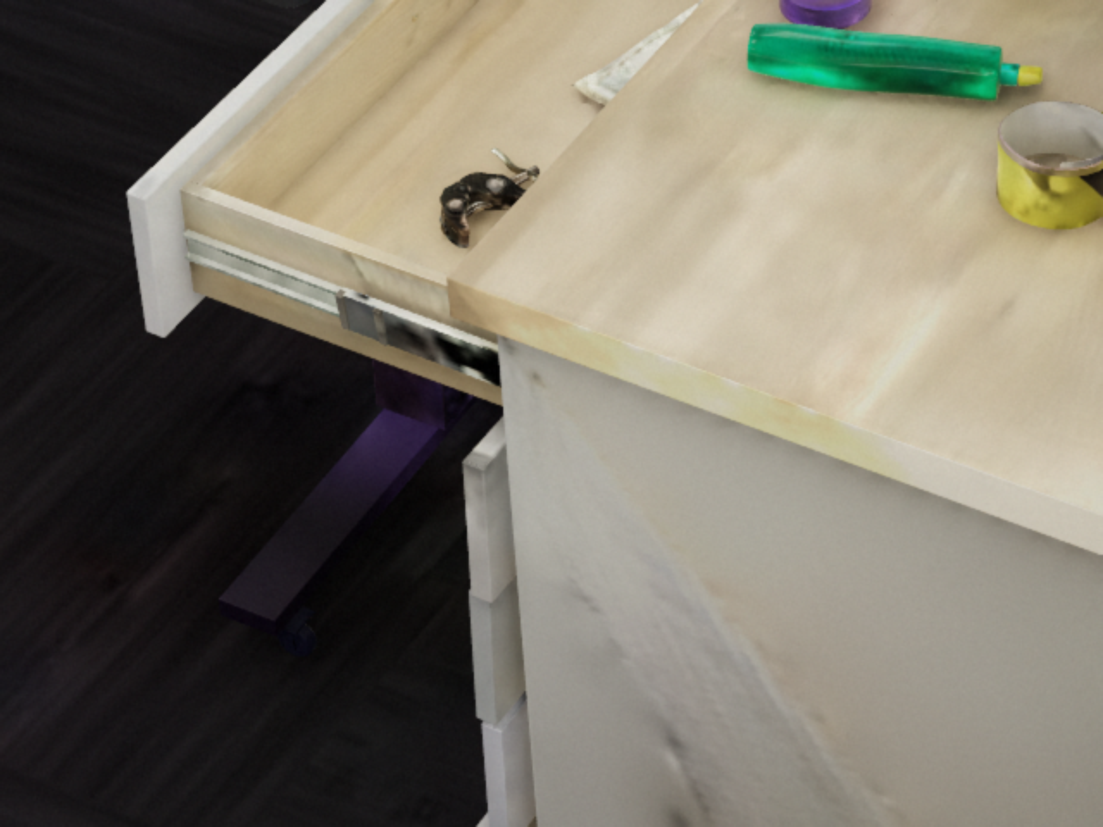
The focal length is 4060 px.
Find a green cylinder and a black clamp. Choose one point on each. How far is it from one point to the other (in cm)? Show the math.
Green cylinder: at (848, 71), depth ≈ 300.4 cm
Black clamp: at (504, 195), depth ≈ 315.7 cm
Difference across the image ≈ 27.0 cm
Depth difference = 315.7 - 300.4 = 15.3 cm
Distance = √(difference across the image² + depth difference²) = √(27.0² + 15.3²) = 31.0 cm
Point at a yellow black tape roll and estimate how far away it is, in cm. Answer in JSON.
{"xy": [1046, 131], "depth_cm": 293.6}
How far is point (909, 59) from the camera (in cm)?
299.6
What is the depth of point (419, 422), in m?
3.976
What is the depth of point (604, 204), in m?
2.935
